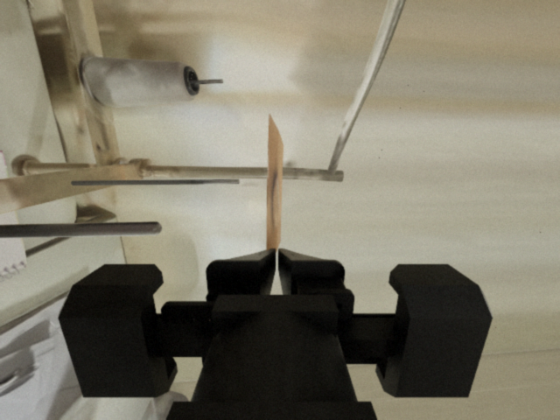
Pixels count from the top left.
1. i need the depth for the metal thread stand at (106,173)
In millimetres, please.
241 millimetres.
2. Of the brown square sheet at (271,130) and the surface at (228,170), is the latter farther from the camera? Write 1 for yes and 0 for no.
1
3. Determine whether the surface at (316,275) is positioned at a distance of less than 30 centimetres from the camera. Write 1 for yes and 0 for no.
1
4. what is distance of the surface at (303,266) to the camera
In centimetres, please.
11.8 centimetres.
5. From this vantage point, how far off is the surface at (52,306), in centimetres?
32.0 centimetres.
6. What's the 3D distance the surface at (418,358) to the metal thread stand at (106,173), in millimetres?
305 millimetres.
